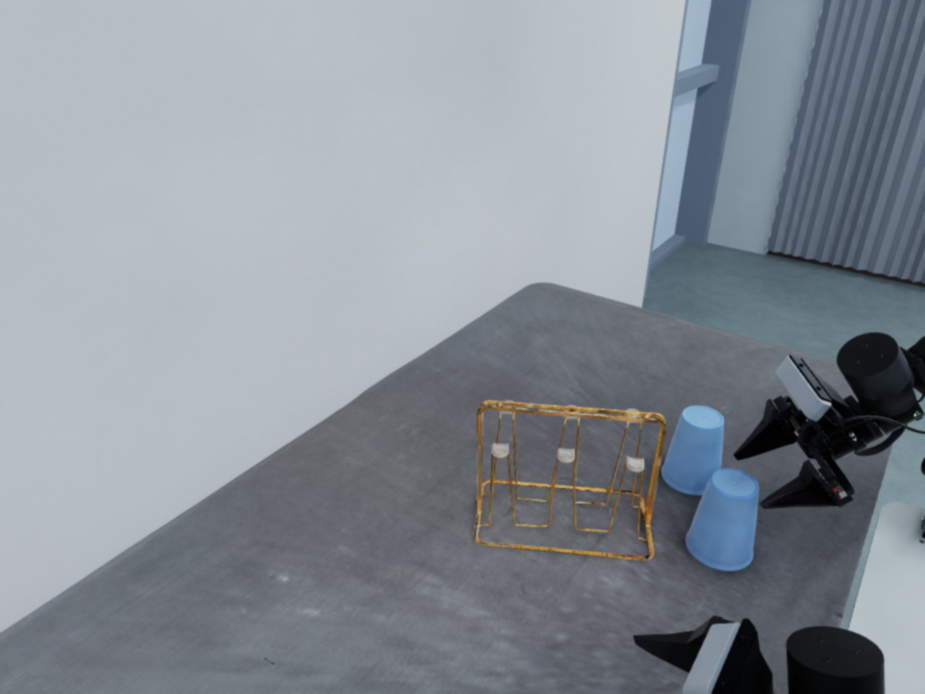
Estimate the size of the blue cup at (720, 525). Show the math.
Real size ≈ 12.7 cm
Opposite edges: (717, 570), (726, 468)
Apparent size = √((726 - 717)² + (570 - 468)²) = 102 px
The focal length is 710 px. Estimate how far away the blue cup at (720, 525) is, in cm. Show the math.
Distance = focal length × real size / apparent size = 710 × 12.7 / 102 = 88.4 cm
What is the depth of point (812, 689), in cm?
48.6
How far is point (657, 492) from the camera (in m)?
1.010
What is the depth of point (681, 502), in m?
0.992
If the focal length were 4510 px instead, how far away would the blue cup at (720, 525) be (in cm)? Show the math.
Distance = focal length × real size / apparent size = 4510 × 12.7 / 102 = 561.5 cm
